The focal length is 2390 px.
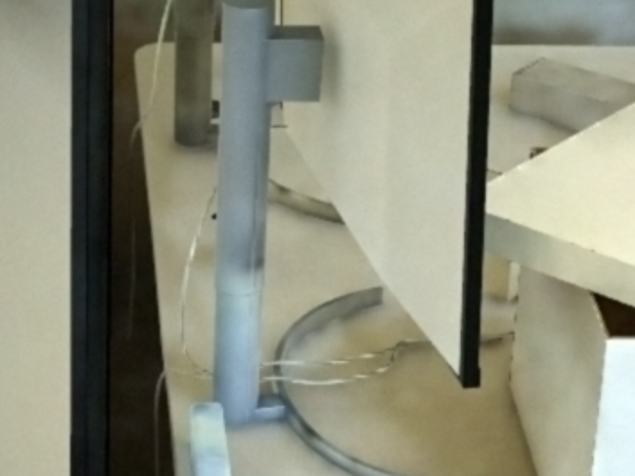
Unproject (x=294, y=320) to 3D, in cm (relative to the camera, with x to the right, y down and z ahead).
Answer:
(-2.4, 8.7, 250.0)

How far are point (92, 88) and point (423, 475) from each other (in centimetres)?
130.7

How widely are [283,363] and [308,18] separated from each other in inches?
14.03

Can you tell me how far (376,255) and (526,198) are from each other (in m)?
0.141

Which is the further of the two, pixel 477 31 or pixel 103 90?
pixel 103 90

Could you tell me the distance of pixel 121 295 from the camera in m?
3.560

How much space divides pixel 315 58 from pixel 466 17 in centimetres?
30.3

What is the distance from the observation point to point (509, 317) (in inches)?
99.63

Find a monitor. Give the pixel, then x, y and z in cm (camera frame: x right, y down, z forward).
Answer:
[367, 115], at (4.4, -10.6, 207.1)

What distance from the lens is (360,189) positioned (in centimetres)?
212.3

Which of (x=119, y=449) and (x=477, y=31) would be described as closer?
(x=477, y=31)

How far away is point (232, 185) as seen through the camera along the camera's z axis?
86.19 inches

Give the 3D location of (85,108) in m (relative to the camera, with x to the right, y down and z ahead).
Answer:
(-0.339, -0.189, 3.514)

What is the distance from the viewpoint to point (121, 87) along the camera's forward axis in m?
3.410

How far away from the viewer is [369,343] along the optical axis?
2.463m

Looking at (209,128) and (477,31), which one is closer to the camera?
(477,31)

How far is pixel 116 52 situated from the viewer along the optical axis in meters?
3.386

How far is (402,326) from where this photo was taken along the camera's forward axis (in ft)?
8.206
